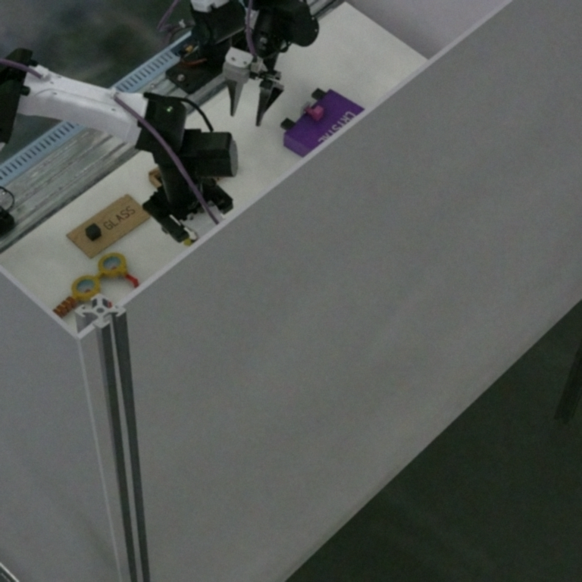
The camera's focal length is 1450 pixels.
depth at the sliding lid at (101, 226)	8.1 feet.
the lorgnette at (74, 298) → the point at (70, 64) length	1.8 feet.
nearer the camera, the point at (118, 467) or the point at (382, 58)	The point at (118, 467).
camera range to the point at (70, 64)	8.8 feet.
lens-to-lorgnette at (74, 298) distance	7.8 feet.
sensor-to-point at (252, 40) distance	8.0 feet.
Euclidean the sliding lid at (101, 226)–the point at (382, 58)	2.1 feet.
